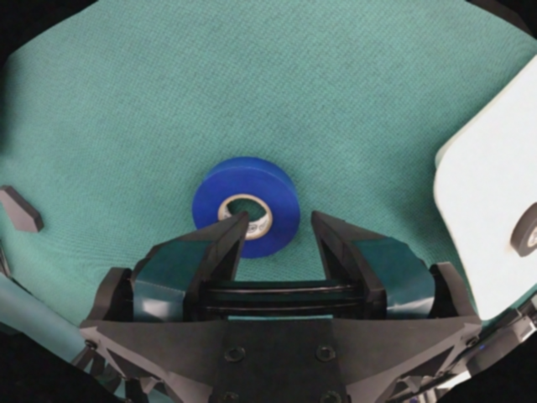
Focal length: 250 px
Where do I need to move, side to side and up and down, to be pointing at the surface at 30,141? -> 240 mm left, then 60 mm up
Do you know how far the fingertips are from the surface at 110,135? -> roughly 141 mm
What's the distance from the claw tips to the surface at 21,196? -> roughly 298 mm
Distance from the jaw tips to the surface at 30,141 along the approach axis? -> roughly 24 mm
